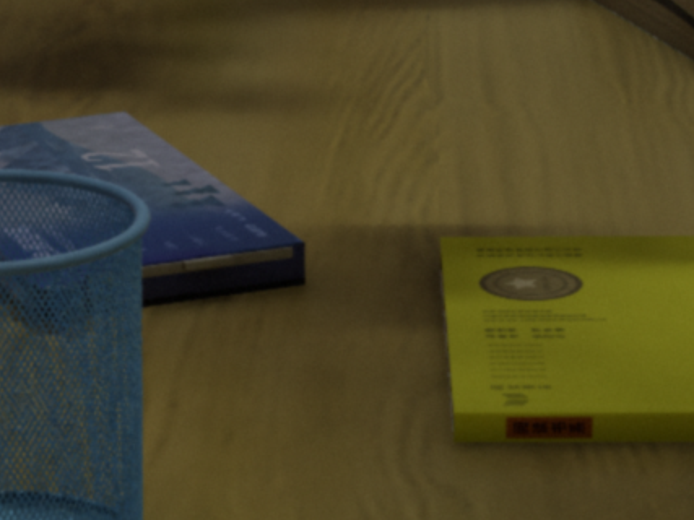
The depth of the yellow book seen at (607, 330) is 1.12 m.
Taking depth into account, the spot at pixel (275, 338) and the yellow book seen at (607, 330) are 0.11 m apart.
The picture puts the spot at pixel (451, 519) at a depth of 0.99 m.
